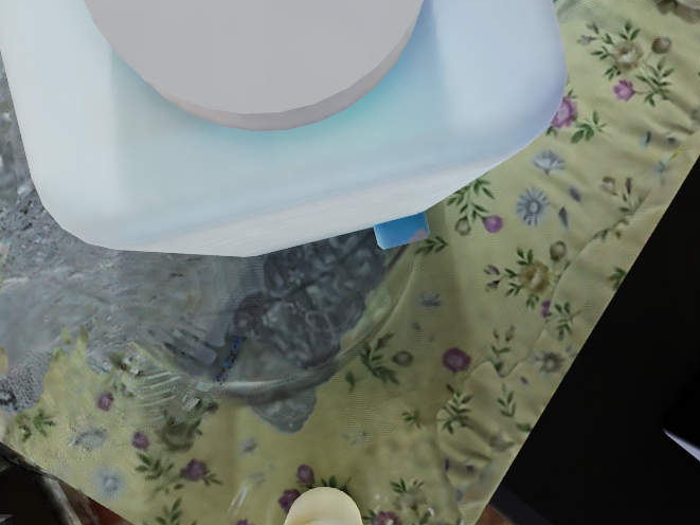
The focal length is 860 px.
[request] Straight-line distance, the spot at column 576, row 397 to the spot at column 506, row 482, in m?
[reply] 0.138 meters
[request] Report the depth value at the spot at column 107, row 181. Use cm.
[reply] 25.5 centimeters
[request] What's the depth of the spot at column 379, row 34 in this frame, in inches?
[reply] 8.8 inches
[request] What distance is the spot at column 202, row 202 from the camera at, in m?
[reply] 0.257 meters
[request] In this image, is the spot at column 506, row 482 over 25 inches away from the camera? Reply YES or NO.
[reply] YES
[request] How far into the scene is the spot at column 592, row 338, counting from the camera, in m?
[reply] 1.081 meters
